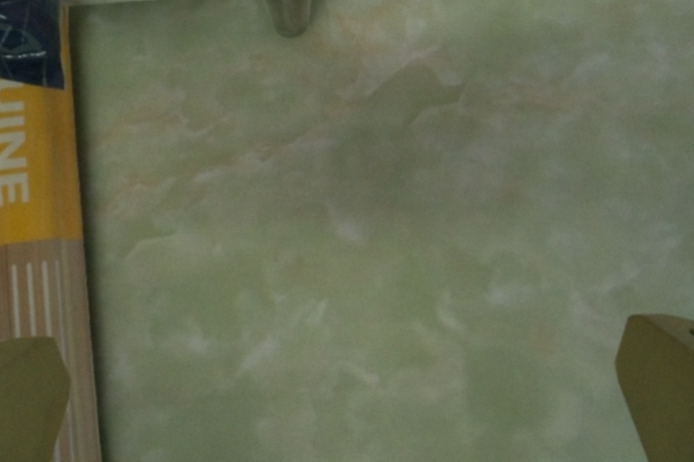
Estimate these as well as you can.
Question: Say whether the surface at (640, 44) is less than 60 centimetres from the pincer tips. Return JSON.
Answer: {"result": true}

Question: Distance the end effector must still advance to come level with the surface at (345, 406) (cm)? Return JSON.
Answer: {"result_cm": 10.1}

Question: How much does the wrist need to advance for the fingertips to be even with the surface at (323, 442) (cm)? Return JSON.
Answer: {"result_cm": 9.0}

